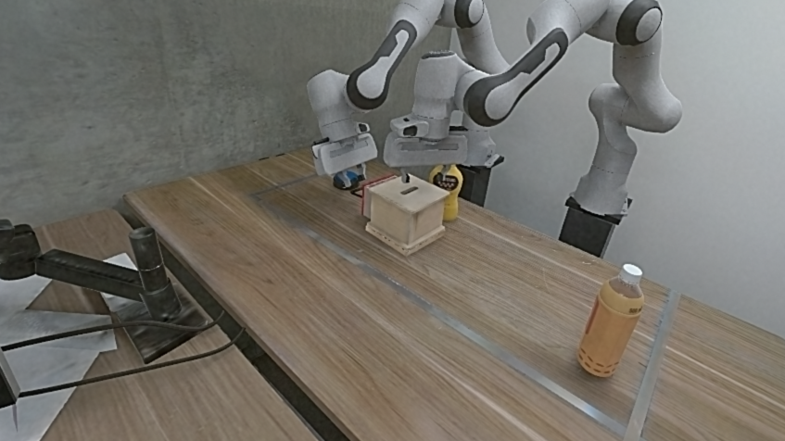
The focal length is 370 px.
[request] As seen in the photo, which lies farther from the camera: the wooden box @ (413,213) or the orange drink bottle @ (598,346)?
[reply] the wooden box
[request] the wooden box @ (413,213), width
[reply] about 18.8 centimetres
